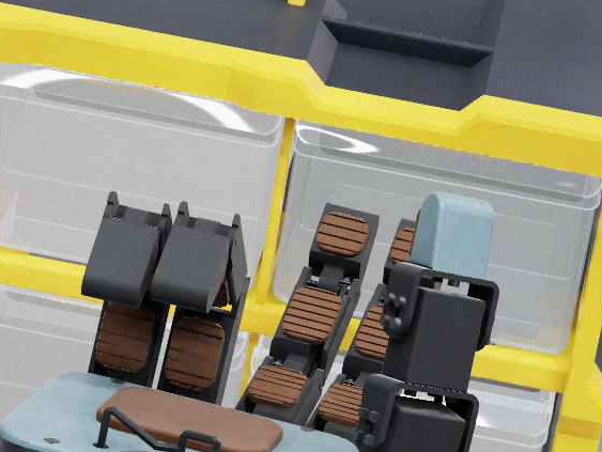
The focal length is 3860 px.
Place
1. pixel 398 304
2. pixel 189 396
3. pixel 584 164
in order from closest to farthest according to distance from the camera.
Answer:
pixel 398 304 < pixel 189 396 < pixel 584 164

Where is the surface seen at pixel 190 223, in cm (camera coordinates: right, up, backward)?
(-3.7, 0.1, -129.4)

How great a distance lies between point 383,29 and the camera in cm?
146.1

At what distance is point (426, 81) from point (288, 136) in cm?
5.8

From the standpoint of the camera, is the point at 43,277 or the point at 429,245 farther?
the point at 43,277

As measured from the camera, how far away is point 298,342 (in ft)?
4.500

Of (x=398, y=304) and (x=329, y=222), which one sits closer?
(x=398, y=304)

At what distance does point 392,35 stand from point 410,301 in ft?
0.848

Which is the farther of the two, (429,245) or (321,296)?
(321,296)

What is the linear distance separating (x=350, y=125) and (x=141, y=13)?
9.3cm

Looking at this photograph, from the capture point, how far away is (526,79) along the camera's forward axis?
4.718 feet

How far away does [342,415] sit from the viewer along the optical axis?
52.49 inches

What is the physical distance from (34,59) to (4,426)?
22.3 centimetres

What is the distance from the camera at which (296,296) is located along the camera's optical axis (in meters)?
1.384

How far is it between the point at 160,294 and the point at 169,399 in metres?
0.044

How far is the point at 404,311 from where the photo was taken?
48.11 inches

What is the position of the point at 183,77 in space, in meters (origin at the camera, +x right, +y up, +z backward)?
(-0.043, 0.055, -1.415)

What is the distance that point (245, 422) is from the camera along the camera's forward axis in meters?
1.280

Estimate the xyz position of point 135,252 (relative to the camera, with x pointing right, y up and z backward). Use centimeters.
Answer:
(-5.5, -0.9, -127.3)

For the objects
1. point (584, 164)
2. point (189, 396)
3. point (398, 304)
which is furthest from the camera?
point (584, 164)

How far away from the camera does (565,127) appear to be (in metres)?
1.402

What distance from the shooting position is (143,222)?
1.283 m

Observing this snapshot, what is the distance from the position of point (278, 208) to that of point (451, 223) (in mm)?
220
